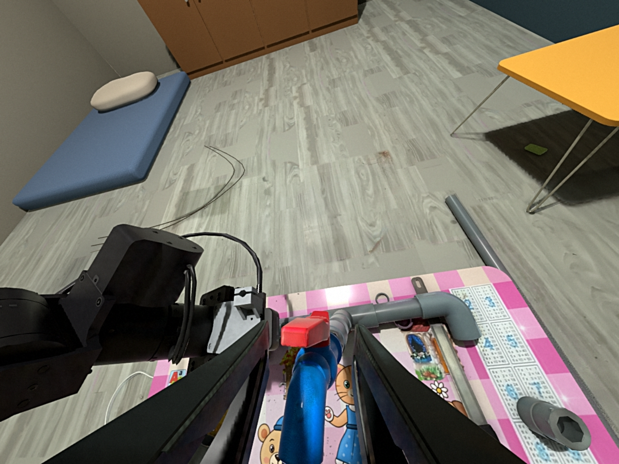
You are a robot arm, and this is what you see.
If I'm looking through this camera, how far away is the low table at (595, 94) in mm? Reply in plain English. Measured from the camera, the low table at (595, 94) is 450 mm away.
Tell me the distance from the viewpoint to the hacksaw blade at (446, 345). Give it in mm. Reply in plain English. From the lens, the hacksaw blade at (446, 345) is about 267 mm away.
Report the point-to-point distance between the gray pipe at (478, 239) and the hacksaw blade at (446, 345). Give it in mm. Reply in plain English. Measured in 3D, the distance from the gray pipe at (478, 239) to the hacksaw blade at (446, 345) is 458 mm.
Of the two, the spot at pixel (323, 416) and the gray pipe at (478, 239), which one is farther back? Reply in plain English. Between the spot at pixel (323, 416) and the gray pipe at (478, 239), the greater distance from the camera belongs to the gray pipe at (478, 239).
Quick one: depth of the gray coupling at (566, 431) in mm? Reply in plain English. The gray coupling at (566, 431) lies at roughly 197 mm from the camera.
